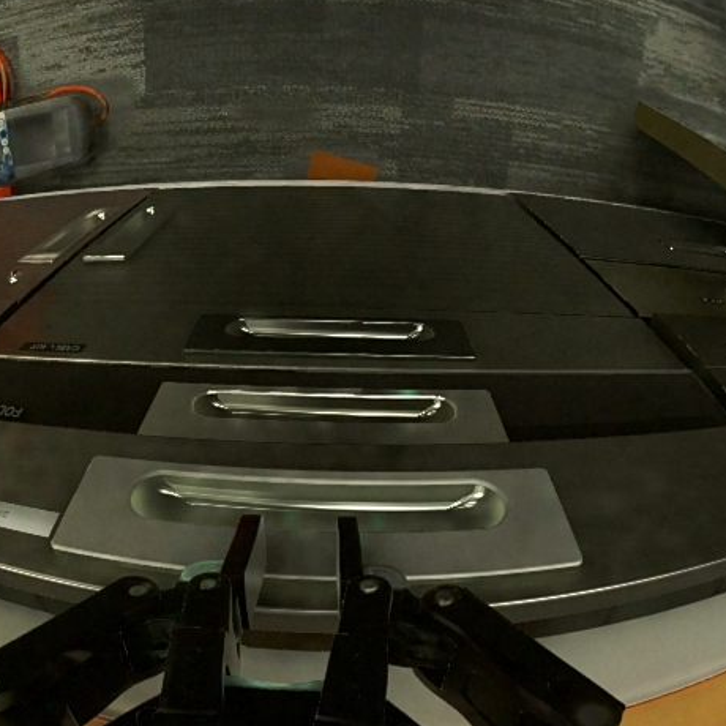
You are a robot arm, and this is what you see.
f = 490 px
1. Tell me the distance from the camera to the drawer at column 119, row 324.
0.347 m
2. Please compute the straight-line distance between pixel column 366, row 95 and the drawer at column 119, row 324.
0.687 m
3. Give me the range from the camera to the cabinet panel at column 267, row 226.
0.552 m
